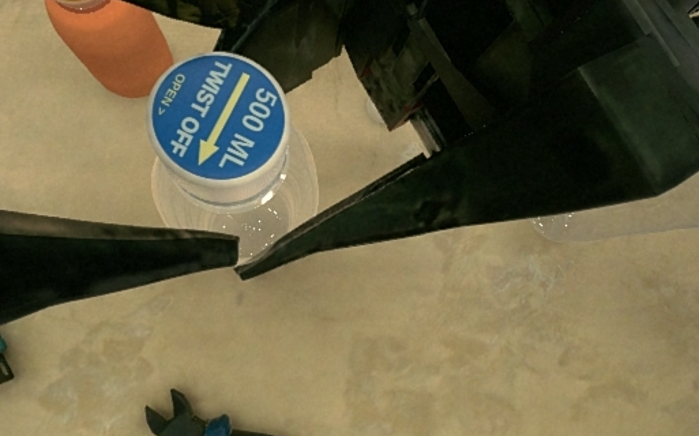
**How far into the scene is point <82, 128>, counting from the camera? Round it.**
approximately 27 cm

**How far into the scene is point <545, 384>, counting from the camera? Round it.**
approximately 32 cm

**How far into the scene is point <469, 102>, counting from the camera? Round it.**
approximately 10 cm

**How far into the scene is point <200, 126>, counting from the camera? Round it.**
approximately 7 cm

